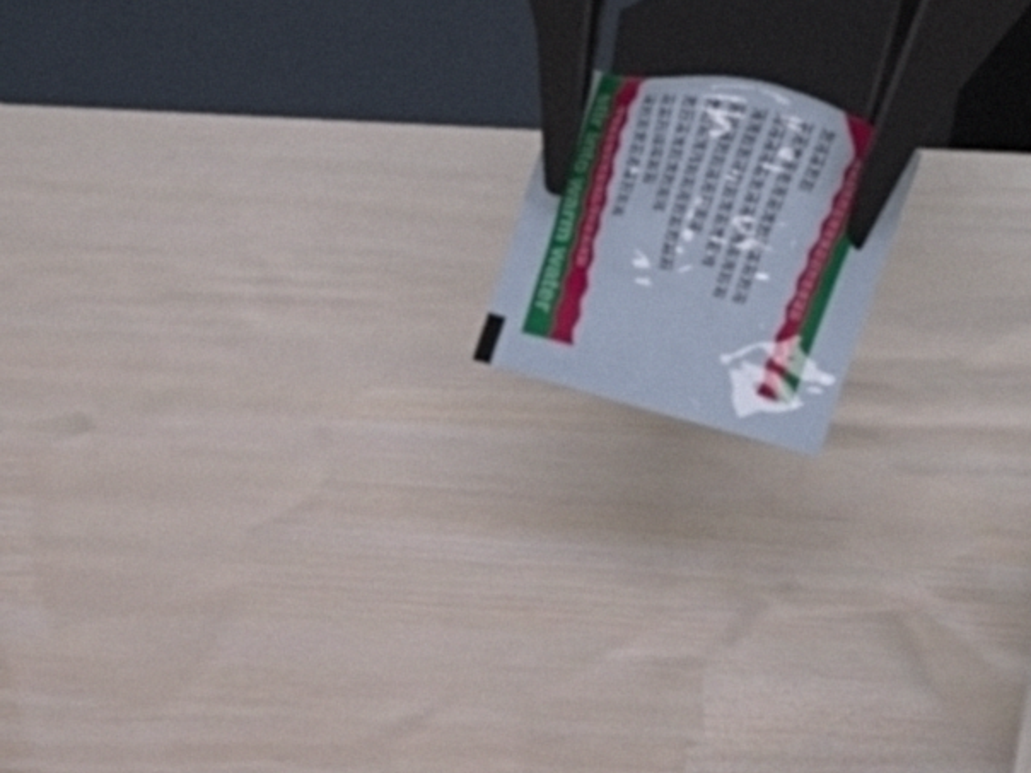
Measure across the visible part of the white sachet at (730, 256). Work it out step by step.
True size ≈ 6.8 cm
Endpoints: (526, 191), (870, 302)
Size in pixels = √((870 - 526)² + (302 - 191)²) = 361 px
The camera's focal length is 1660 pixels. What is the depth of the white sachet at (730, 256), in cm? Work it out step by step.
Depth = focal length × true size / size in pixels = 1660 × 6.8 / 361 = 31.3 cm
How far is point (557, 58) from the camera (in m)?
0.29
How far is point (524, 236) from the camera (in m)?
0.31
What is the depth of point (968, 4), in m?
0.27
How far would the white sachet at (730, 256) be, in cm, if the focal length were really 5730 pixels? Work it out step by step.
Depth = focal length × true size / size in pixels = 5730 × 6.8 / 361 = 107.9 cm
